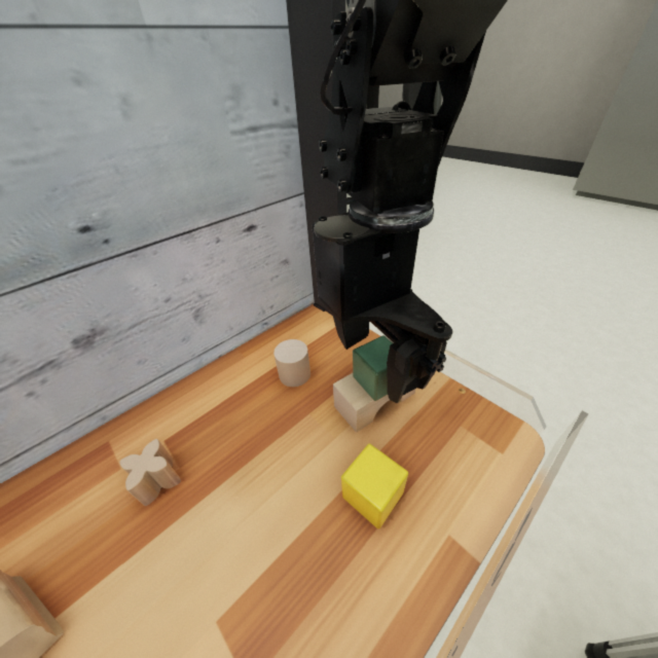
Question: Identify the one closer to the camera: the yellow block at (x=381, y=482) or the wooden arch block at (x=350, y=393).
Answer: the yellow block

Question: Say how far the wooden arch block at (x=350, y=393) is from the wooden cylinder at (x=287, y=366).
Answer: 5.7 cm

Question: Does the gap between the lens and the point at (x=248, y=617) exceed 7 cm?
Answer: yes

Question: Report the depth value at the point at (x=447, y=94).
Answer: 12.4 cm

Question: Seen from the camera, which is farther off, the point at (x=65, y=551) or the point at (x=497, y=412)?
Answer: the point at (x=497, y=412)

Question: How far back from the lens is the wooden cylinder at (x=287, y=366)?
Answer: 25.0 cm

